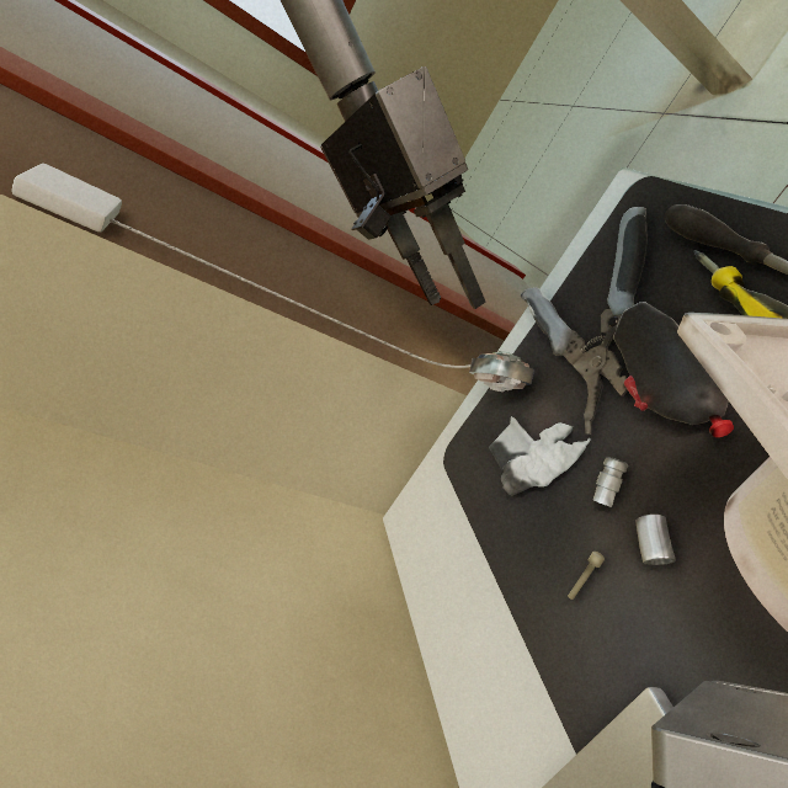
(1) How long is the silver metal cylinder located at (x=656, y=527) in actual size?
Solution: My estimate is 0.033 m.
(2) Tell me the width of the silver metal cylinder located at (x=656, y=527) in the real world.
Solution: I'd estimate 0.019 m.
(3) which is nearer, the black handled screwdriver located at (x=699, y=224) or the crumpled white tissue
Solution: The black handled screwdriver is closest.
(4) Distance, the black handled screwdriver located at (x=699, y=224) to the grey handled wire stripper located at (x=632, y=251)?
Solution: approx 0.061 m
